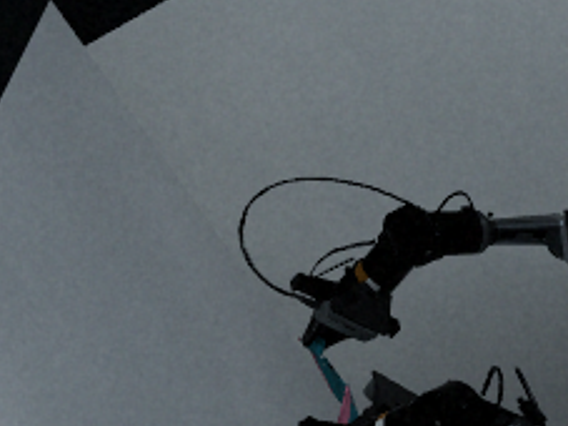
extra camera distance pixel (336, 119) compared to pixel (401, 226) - 0.76 m
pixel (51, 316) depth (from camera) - 2.20 m
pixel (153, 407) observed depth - 2.36 m
